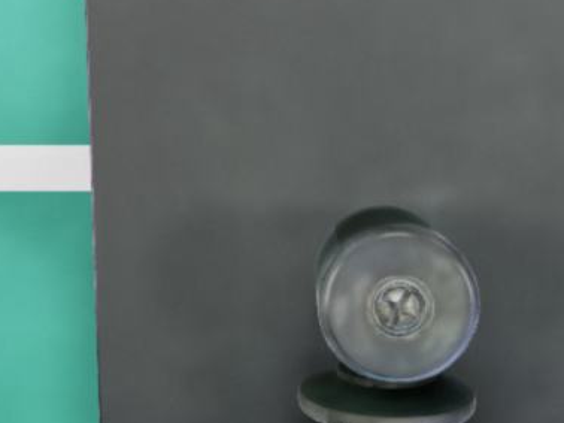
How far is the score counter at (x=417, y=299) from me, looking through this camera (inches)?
It's about 6.5 inches away.

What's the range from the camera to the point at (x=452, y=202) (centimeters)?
Depth: 19.5 centimeters.

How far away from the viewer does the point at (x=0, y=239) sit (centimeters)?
Close to 31.5 centimeters.

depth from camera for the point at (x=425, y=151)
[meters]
Roughly 0.194 meters.

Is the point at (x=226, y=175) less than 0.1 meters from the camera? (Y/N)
N

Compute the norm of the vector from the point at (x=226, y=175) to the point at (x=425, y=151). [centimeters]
About 3.8 centimeters.

